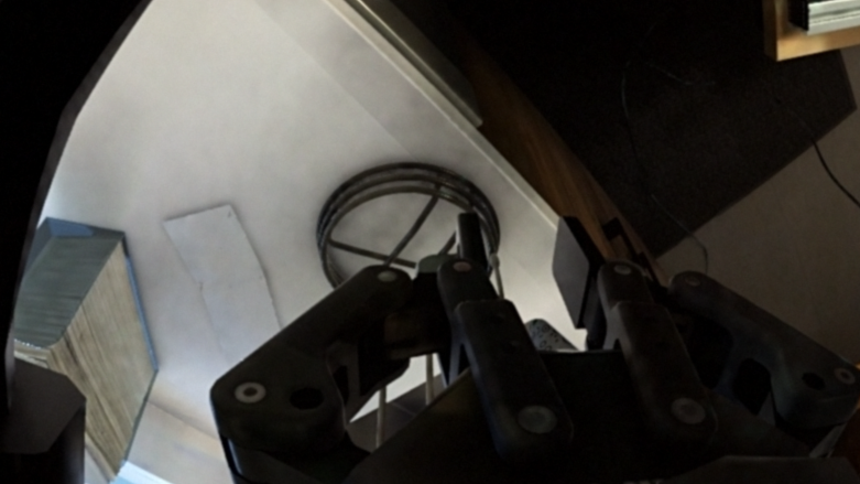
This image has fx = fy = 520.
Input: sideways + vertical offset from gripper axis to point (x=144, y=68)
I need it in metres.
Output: left 0.263 metres and up 0.044 metres
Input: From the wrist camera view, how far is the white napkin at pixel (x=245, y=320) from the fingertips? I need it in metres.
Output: 0.446 metres
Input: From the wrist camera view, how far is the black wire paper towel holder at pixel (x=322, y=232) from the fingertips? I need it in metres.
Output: 0.302 metres
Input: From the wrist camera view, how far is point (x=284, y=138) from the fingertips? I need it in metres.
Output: 0.296 metres
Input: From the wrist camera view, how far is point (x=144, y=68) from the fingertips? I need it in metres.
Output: 0.356 metres
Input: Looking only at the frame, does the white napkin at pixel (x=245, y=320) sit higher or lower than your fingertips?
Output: lower
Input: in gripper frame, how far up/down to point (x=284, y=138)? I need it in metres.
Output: down 0.026 metres
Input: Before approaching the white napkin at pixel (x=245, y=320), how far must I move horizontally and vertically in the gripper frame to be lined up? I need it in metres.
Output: left 0.229 metres and down 0.238 metres
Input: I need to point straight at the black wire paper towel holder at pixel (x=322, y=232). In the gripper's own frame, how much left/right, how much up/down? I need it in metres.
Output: left 0.122 metres and down 0.110 metres
